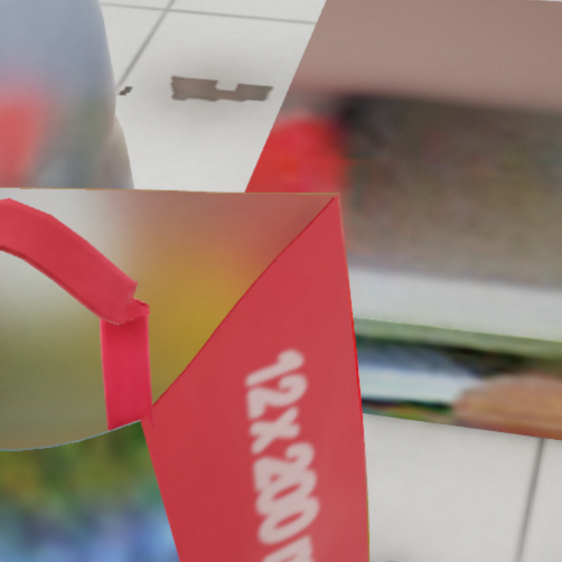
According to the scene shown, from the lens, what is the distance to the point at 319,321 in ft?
2.000

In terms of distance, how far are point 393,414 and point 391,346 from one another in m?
0.061

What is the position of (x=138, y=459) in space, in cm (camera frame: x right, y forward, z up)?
(-5.6, 55.8, -7.0)

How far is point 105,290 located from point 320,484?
0.673ft

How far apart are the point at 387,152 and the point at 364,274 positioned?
12.4 centimetres

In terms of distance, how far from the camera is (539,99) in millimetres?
998

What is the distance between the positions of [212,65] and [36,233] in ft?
2.505

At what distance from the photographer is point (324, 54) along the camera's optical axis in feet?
3.479

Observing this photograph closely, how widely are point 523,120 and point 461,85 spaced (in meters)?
0.060

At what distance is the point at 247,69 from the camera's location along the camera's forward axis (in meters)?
1.208

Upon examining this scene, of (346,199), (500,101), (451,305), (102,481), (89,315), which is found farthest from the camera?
(500,101)

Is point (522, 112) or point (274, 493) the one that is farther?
point (522, 112)

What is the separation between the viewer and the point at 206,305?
24.46 inches

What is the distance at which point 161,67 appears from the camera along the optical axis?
1.221 m

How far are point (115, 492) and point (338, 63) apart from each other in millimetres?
553

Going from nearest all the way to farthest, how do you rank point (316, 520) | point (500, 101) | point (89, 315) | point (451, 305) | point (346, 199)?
point (89, 315) → point (316, 520) → point (451, 305) → point (346, 199) → point (500, 101)

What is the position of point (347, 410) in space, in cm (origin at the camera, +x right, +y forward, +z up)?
(3.1, 65.8, -6.0)

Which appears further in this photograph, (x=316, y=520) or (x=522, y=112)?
(x=522, y=112)

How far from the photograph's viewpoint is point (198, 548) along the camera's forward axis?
1.954 feet

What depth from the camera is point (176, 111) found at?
1.171 metres

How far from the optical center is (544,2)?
1.091 meters

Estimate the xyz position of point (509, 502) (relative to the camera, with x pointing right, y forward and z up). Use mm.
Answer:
(137, 846, -132)

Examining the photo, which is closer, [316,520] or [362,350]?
[316,520]
